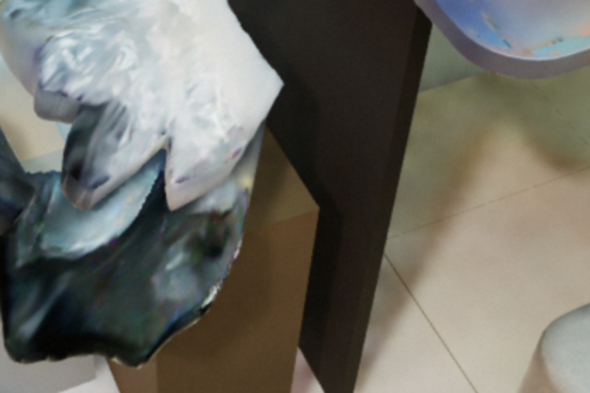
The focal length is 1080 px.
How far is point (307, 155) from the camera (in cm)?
115.4
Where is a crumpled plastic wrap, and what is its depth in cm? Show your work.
Location: (141, 64)
Edges: (50, 121), (240, 26)
Apparent size = sqrt((240 - 50)**2 + (121 - 26)**2) = 212 px
Real size ~ 18.6 cm
Depth = focal length * real size / apparent size = 1080 * 18.6 / 212 = 94.8 cm
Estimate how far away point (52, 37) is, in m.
0.976
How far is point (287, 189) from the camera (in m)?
0.994
